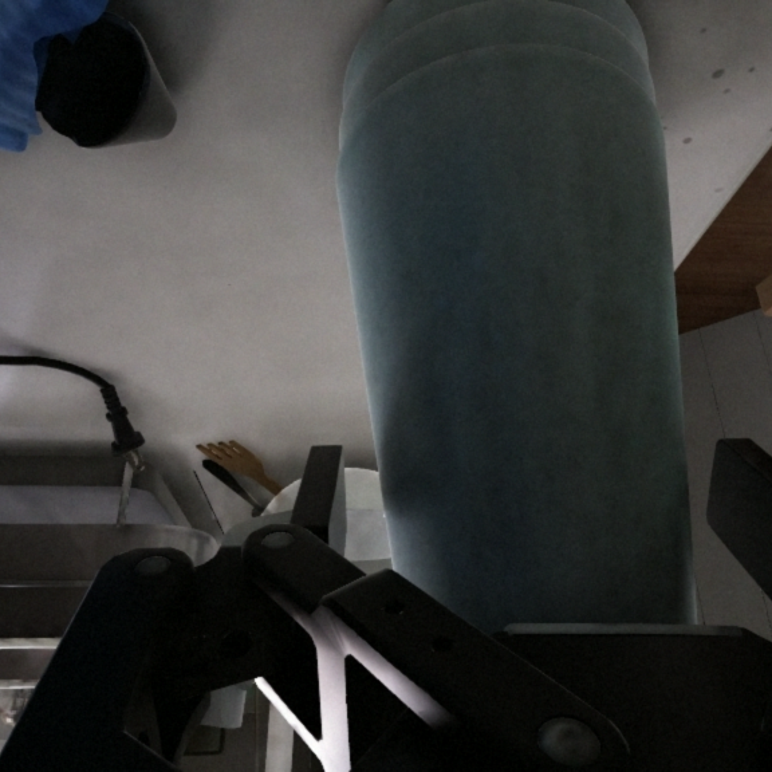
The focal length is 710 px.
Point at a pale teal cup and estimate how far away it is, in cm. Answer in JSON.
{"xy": [554, 398], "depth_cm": 13.0}
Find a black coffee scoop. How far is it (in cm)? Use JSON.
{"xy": [114, 65], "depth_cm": 19.5}
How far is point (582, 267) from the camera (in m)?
0.139
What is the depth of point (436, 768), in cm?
7.4
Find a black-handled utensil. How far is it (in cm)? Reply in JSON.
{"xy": [227, 476], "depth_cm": 49.5}
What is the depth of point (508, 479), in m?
0.127
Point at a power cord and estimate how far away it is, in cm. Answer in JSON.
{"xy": [117, 412], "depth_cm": 37.3}
